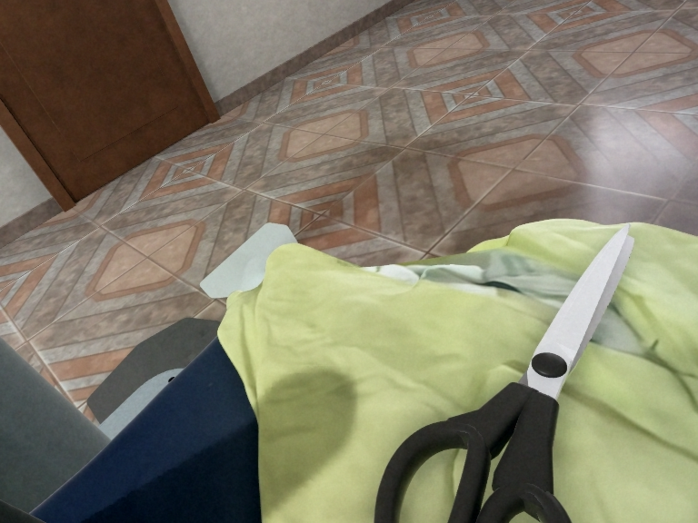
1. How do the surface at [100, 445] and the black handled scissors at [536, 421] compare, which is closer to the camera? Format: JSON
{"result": "black handled scissors at [536, 421]"}
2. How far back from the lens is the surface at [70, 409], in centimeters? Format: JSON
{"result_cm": 46.8}
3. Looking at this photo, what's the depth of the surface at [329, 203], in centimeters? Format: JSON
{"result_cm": 181.8}
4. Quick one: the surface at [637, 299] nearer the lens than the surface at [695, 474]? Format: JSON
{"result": false}
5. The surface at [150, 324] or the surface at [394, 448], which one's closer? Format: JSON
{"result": "surface at [394, 448]"}
